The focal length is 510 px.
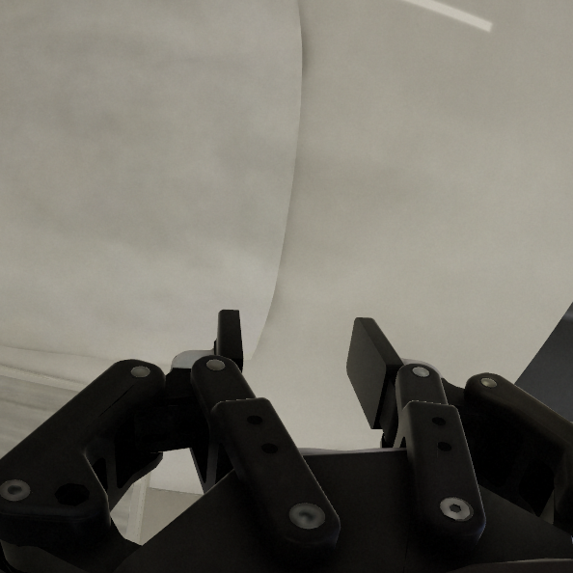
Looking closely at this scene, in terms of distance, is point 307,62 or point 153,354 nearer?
point 307,62

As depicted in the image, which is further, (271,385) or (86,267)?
(271,385)

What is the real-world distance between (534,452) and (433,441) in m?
0.036

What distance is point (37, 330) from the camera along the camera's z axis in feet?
0.760

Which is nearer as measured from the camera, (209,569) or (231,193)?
(209,569)

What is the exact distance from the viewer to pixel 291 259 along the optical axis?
220 mm

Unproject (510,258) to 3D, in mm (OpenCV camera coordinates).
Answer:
(109, -13, 230)

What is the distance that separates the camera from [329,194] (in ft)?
0.659

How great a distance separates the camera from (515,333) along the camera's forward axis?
263 millimetres

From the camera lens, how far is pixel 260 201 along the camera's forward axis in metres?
0.198

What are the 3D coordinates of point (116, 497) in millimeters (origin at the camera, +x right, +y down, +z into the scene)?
(-38, 49, 105)

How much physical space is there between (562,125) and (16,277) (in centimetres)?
25.1

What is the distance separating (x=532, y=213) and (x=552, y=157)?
0.093ft

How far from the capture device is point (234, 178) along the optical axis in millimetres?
191

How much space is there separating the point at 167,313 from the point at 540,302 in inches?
7.59

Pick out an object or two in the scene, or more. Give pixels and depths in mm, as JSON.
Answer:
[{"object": "white sheet", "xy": [111, 104], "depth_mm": 167}]

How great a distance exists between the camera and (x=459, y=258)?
0.227m

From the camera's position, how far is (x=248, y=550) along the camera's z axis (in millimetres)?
72
